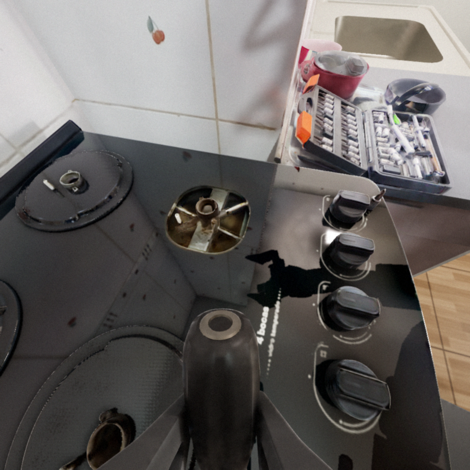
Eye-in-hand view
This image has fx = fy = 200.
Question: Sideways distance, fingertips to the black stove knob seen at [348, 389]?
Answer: Right 92 mm

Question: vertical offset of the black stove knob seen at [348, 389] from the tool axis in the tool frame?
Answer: Down 52 mm

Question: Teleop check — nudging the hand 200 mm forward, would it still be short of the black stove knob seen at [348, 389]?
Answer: No

